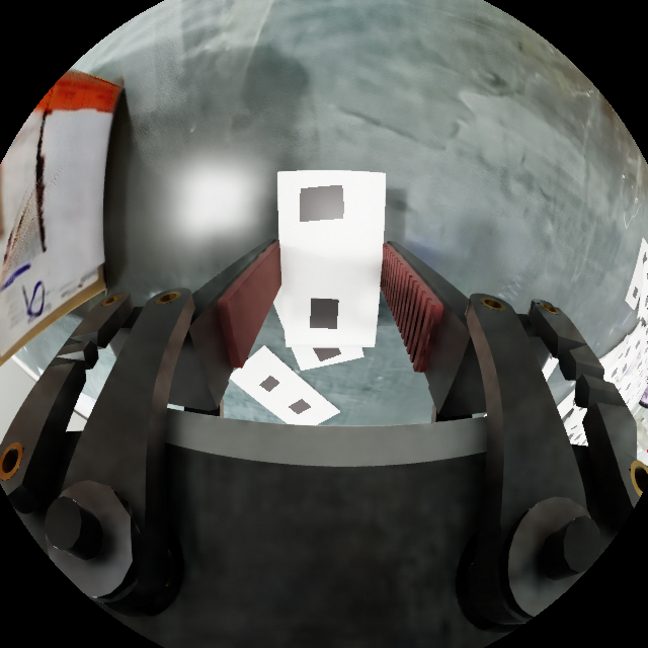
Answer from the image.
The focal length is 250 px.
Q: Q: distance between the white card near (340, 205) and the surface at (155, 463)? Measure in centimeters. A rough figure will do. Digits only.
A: 11
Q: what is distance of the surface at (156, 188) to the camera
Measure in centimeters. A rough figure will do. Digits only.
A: 13
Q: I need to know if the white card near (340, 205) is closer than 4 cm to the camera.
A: no
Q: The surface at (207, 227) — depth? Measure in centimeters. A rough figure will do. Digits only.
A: 15
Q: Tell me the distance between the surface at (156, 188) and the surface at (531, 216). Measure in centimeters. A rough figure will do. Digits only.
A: 28
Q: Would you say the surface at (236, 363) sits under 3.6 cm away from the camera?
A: no
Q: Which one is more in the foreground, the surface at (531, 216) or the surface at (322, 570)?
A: surface at (322, 570)
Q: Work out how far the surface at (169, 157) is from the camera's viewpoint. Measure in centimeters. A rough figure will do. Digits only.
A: 12
